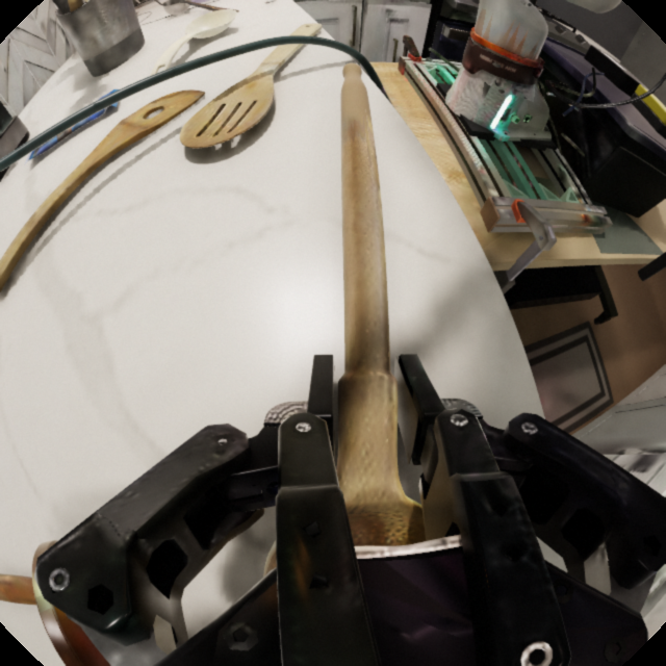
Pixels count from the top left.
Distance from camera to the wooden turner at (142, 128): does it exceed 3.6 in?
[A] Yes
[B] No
[A] Yes
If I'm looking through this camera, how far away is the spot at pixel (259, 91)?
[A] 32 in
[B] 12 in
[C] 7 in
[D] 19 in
[C] 7 in
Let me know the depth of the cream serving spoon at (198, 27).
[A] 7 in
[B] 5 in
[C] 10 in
[C] 10 in
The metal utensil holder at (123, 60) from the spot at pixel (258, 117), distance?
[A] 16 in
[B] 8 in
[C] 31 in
[A] 16 in
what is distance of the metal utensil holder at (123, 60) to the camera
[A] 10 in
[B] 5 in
[A] 10 in
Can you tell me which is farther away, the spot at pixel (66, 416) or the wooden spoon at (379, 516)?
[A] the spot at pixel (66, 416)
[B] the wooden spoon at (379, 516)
[A] the spot at pixel (66, 416)
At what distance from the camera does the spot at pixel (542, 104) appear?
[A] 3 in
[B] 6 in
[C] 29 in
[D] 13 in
[D] 13 in
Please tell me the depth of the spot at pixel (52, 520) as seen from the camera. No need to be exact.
4 in
